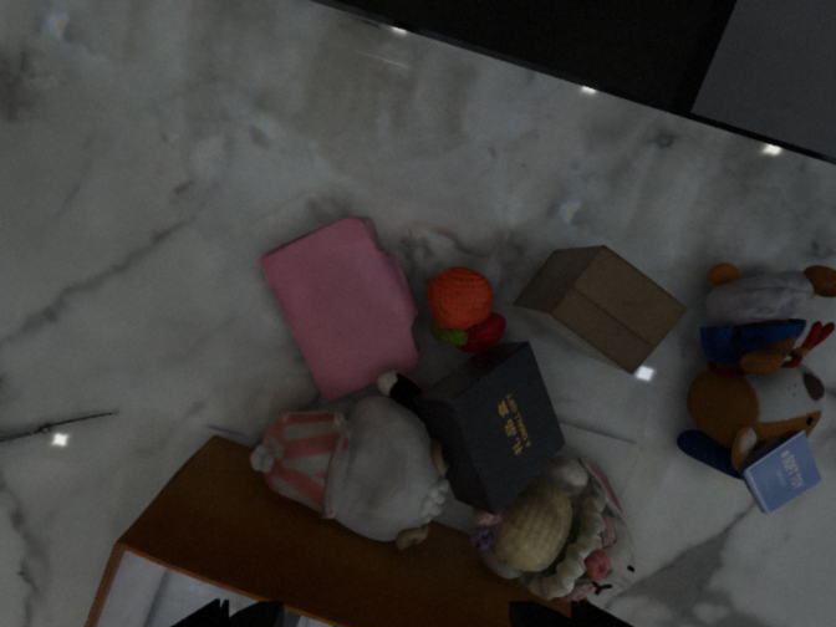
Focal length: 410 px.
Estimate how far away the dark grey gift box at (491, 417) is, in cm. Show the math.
True size ≈ 8.2 cm
Edges: (466, 359), (522, 490)
Size in pixels = √((522 - 466)² + (490 - 359)²) = 142 px
Distance = focal length · true size / size in pixels = 410 · 8.2 / 142 = 23.7 cm
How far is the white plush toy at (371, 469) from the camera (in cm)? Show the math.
True size ≈ 8.9 cm
Edges: (297, 501), (438, 442)
Size in pixels = √((438 - 297)² + (501 - 442)²) = 153 px
Distance = focal length · true size / size in pixels = 410 · 8.9 / 153 = 23.8 cm
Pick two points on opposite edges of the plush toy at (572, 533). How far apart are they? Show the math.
True size ≈ 9.3 cm
Edges: (503, 578), (619, 504)
Size in pixels = √((619 - 503)² + (578 - 504)²) = 138 px
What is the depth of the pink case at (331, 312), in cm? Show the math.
True size ≈ 7.8 cm
Edges: (291, 331), (406, 280)
Size in pixels = √((406 - 291)² + (331 - 280)²) = 126 px
Distance = focal length · true size / size in pixels = 410 · 7.8 / 126 = 25.4 cm
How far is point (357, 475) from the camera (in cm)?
23.1
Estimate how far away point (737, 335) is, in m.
0.236
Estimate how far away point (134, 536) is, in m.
0.182
